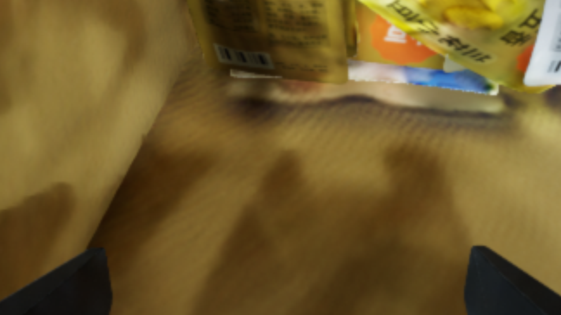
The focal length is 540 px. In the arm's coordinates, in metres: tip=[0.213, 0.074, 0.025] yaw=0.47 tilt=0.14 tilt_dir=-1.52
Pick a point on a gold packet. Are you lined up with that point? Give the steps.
Gold packet: at (449, 2)
Spot straight below the gripper: (317, 27)
Gap right in the picture ≈ 0.052 m
Gap up in the picture ≈ 0.014 m
Picture right, in the arm's axes = (cos(yaw), sin(yaw)) = (cos(0.47), sin(0.47)) = (0.892, 0.453)
Picture up, in the arm's axes = (-sin(yaw), cos(yaw)) = (-0.453, 0.892)
Move = gap right × picture right + gap up × picture up = 0.052 × (0.892, 0.453) + 0.014 × (-0.453, 0.892) = (0.040, 0.036) m
New position = tip + move = (0.213, 0.074) + (0.040, 0.036) = (0.253, 0.110) m
Distance to move = √(0.040² + 0.036²) = 0.054 m
Lined up (within 0.02 m)? 0.054 ≥ 0.02, so no
